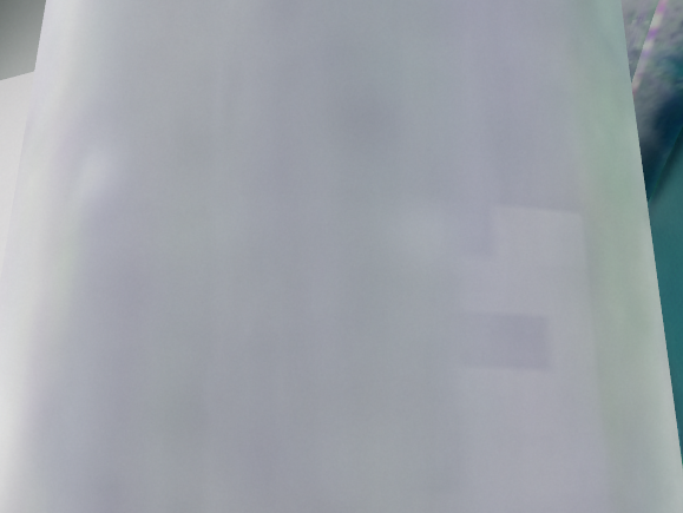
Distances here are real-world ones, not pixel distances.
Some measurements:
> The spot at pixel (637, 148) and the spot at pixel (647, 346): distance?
0.5 inches.
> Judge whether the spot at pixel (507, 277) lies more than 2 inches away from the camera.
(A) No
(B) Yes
A
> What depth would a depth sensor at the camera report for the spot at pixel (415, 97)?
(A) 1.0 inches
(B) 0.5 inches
A
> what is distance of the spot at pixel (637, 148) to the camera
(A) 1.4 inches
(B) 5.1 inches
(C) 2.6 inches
A
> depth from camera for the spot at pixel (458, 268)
0.9 inches.
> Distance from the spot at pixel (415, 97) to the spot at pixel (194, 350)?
0.6 inches.
